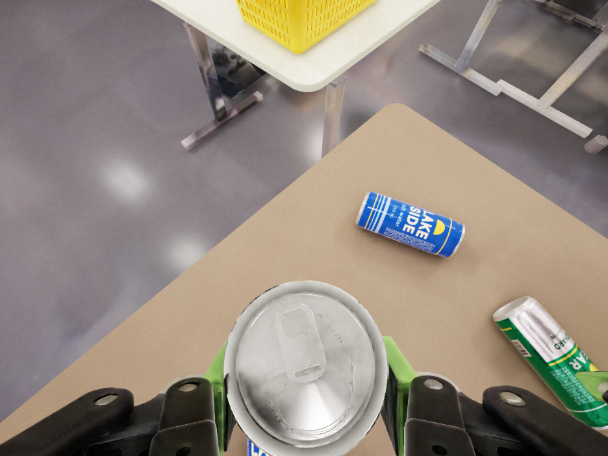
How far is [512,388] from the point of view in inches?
3.03

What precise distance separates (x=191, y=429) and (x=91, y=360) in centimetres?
40.8

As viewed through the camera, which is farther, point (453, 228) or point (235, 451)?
point (453, 228)

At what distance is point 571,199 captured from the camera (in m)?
1.460

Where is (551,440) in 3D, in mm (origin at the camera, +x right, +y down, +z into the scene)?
(53, 45, 61)

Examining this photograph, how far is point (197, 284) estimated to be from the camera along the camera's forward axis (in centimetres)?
39.7

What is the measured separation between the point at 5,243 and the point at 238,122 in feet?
4.226

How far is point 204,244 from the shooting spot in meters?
1.373

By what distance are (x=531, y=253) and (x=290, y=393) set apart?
0.458 metres

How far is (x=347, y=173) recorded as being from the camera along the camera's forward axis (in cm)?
46.9

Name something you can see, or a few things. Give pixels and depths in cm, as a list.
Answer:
- blue drink can [442,229]: 37.1 cm

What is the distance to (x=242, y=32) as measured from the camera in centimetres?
61.5

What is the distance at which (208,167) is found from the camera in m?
1.550

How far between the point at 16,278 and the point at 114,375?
1.445 m

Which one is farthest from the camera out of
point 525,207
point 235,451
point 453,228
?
point 525,207

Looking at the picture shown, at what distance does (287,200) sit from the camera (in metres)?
0.450

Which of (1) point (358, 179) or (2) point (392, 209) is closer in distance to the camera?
(2) point (392, 209)

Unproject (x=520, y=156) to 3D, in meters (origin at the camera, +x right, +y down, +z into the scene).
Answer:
(1.168, -0.388, 1.568)
